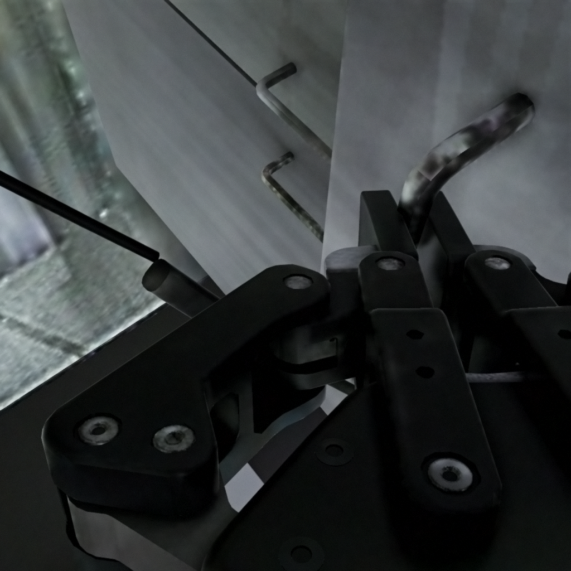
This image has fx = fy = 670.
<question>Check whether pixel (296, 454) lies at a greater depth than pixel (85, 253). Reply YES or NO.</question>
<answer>NO</answer>
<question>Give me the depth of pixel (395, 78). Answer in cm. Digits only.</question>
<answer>18.6</answer>
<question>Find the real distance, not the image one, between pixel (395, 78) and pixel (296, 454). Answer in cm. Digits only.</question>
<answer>12.8</answer>
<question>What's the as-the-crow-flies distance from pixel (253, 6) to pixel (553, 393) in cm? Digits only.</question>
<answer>39.5</answer>
